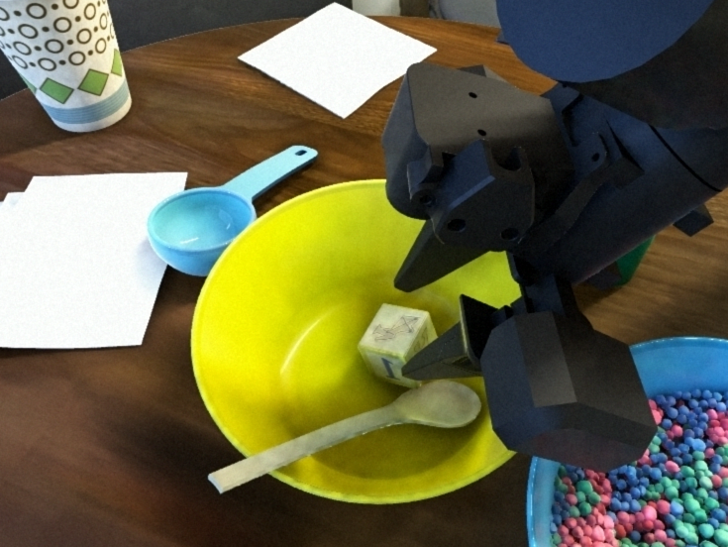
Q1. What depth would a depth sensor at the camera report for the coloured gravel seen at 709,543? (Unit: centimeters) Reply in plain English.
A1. The coloured gravel seen at 709,543 lies at roughly 24.1 centimetres from the camera.

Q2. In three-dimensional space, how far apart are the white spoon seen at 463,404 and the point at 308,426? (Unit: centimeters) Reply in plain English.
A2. The distance separating the white spoon seen at 463,404 and the point at 308,426 is roughly 8.1 centimetres.

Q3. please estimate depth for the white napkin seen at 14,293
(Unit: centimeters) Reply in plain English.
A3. Relative to the camera, the white napkin seen at 14,293 sits at a depth of 36.9 centimetres.

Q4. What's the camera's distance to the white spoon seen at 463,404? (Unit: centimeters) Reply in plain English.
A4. The distance from the camera to the white spoon seen at 463,404 is 31.9 centimetres.

